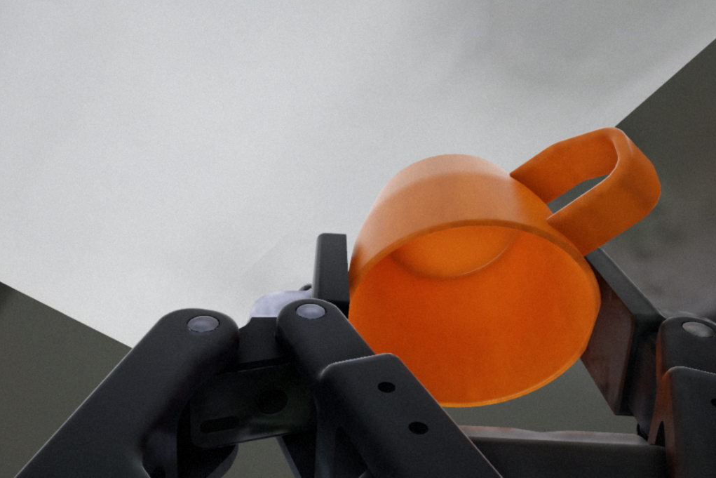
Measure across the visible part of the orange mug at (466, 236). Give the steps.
Actual span ≈ 5.3 cm
Endpoints: (379, 193), (600, 302)
Span in pixels = √((600 - 379)² + (302 - 193)²) = 246 px
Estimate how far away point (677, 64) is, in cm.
26.0
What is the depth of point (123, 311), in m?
0.335
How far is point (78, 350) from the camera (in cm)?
141.0
